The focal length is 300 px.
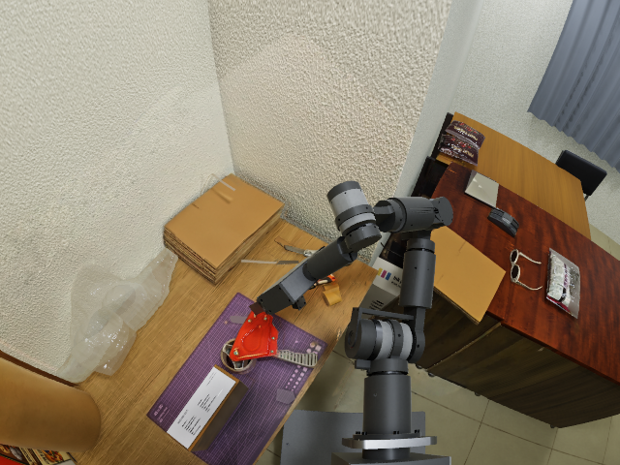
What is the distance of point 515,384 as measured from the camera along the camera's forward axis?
105.2 cm

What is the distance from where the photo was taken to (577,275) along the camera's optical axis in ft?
2.896

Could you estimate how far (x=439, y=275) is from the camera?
90.8cm

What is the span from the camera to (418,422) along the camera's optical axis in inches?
39.65

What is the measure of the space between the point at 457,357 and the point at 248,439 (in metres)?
0.965

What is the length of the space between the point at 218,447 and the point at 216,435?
0.105 feet

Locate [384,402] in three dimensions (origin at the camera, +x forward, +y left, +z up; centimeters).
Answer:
(47.2, -13.2, -30.4)

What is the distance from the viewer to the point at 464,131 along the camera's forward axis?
4.694 feet

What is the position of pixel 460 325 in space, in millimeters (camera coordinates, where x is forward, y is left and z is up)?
(990, -557, -345)

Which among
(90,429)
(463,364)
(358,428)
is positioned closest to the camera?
(90,429)

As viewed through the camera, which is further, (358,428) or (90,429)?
(358,428)

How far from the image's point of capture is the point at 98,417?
58.0cm

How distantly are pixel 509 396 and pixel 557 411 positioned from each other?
0.330 m

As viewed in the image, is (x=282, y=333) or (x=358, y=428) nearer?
(x=282, y=333)

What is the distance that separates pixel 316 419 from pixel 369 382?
67.6 cm

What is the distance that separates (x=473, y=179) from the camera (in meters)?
1.215

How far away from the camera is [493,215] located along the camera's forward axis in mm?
1081
